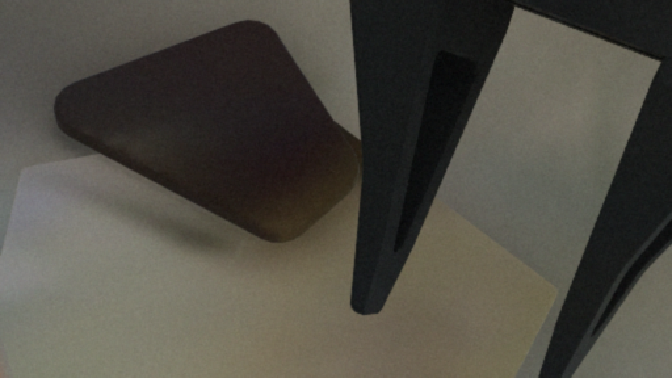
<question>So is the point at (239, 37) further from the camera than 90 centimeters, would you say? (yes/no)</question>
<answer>No.</answer>
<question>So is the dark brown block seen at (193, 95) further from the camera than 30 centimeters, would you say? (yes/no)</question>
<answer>Yes.</answer>
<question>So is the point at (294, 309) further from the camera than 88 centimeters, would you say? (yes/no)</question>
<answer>No.</answer>
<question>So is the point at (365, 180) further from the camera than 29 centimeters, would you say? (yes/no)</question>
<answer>Yes.</answer>
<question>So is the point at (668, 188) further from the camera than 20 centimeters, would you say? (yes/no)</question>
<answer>Yes.</answer>
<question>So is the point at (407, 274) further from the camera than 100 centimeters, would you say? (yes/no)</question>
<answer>No.</answer>
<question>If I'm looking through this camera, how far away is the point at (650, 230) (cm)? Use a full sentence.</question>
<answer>The distance from the camera to the point at (650, 230) comes out to 40.9 centimeters.</answer>
